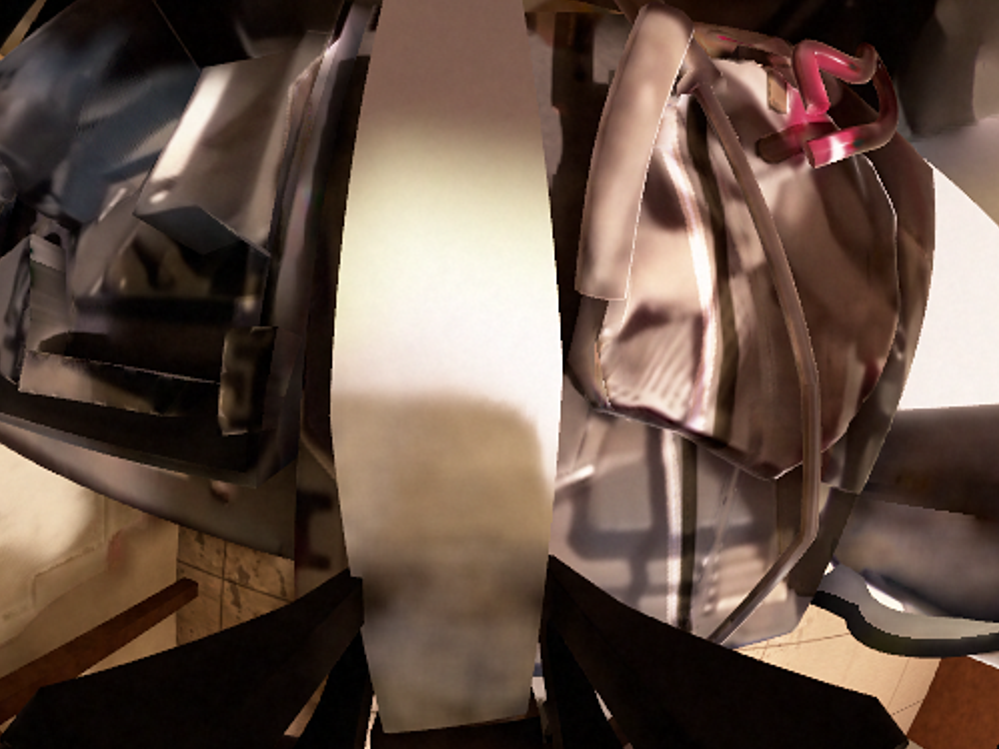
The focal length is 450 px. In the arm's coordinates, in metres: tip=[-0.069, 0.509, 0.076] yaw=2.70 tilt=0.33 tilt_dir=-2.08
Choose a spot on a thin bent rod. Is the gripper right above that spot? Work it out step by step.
Thin bent rod: at (705, 77)
Going straight down, the gripper lands at: (458, 518)
Error right in the image ≈ 0.075 m
Error up in the image ≈ 0.135 m
Image right, in the arm's axes = (cos(yaw), sin(yaw)) = (cos(2.70), sin(2.70)) = (-0.904, 0.427)
Image up, in the arm's axes = (-sin(yaw), cos(yaw)) = (-0.427, -0.904)
Move = error right * image right + error up * image up = 0.075 * (-0.904, 0.427) + 0.135 * (-0.427, -0.904) = (-0.125, -0.090) m
Goal = tip + move = (-0.069, 0.509) + (-0.125, -0.090) = (-0.194, 0.419) m
Length of the move = sqrt((-0.125)^2 + (-0.090)^2) = 0.154 m
Lined up (within 0.02 m)? 0.154 >= 0.02, so no
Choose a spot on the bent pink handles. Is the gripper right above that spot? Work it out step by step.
Bent pink handles: at (801, 53)
Going straight down, the gripper lands at: (458, 518)
Error right in the image ≈ 0.105 m
Error up in the image ≈ 0.141 m
Image right, in the arm's axes = (cos(yaw), sin(yaw)) = (cos(2.70), sin(2.70)) = (-0.904, 0.427)
Image up, in the arm's axes = (-sin(yaw), cos(yaw)) = (-0.427, -0.904)
Move = error right * image right + error up * image up = 0.105 * (-0.904, 0.427) + 0.141 * (-0.427, -0.904) = (-0.155, -0.083) m
Goal = tip + move = (-0.069, 0.509) + (-0.155, -0.083) = (-0.224, 0.426) m
Length of the move = sqrt((-0.155)^2 + (-0.083)^2) = 0.176 m
Lined up (within 0.02 m)? 0.176 >= 0.02, so no
